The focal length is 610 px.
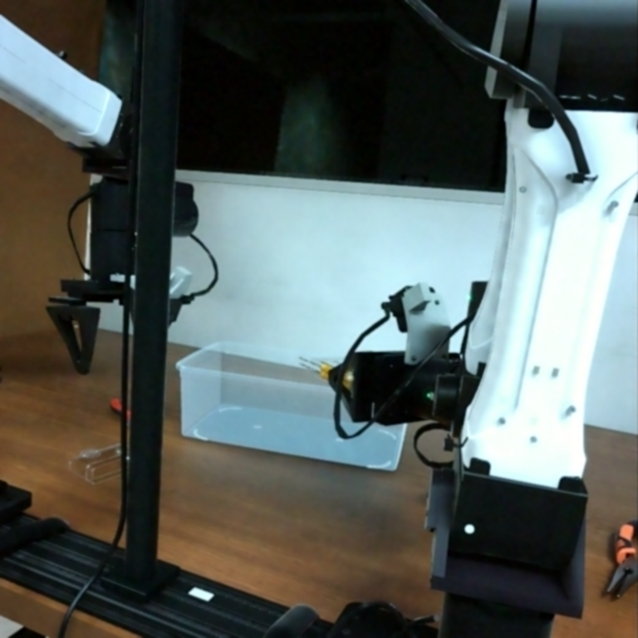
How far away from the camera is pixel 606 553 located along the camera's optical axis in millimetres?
613

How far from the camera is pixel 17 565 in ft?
1.54

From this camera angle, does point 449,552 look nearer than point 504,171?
Yes

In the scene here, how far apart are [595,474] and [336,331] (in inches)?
21.56

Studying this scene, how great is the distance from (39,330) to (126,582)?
1.03 meters

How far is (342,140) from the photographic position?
121.4cm

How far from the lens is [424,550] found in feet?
1.92

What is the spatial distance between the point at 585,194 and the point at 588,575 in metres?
0.43

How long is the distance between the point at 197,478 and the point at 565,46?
576 mm

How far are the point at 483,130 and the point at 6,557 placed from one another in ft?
3.25

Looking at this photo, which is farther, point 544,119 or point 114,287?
point 114,287

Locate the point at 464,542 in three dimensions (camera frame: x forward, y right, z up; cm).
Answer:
(35.3, 8.5, -12.9)

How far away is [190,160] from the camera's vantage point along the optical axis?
53.29 inches

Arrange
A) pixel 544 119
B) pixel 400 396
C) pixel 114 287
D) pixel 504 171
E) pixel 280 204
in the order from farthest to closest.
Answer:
pixel 280 204 > pixel 504 171 > pixel 114 287 > pixel 400 396 > pixel 544 119

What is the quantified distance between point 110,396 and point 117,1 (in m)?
0.95

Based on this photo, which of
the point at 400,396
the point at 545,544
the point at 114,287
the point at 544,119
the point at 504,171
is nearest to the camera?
the point at 544,119

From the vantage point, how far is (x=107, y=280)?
65.4 centimetres

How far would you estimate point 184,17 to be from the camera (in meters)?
1.32

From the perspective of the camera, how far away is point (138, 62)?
0.38 m

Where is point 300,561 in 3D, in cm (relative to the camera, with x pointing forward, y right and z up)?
(54.6, -1.7, -21.8)

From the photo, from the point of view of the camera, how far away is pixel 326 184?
1184 mm

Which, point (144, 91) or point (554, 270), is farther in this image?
point (144, 91)

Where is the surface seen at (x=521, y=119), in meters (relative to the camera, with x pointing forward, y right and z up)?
(0.287, 0.096, 0.094)
